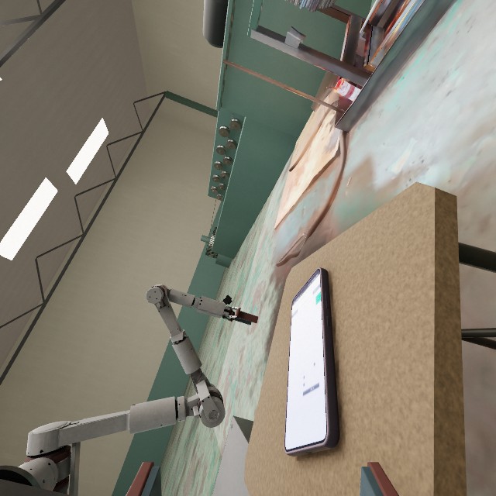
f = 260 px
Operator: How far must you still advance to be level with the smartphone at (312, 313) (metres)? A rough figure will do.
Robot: approx. 0.15 m
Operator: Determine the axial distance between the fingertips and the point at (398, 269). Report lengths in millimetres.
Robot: approx. 74 mm
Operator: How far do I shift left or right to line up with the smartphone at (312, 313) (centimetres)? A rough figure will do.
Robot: right: 6 cm
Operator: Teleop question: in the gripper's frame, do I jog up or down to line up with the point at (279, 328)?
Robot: down
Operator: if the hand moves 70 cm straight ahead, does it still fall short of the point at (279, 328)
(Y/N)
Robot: N
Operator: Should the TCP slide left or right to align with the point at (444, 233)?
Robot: right
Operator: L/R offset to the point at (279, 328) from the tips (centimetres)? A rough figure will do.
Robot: right: 4 cm
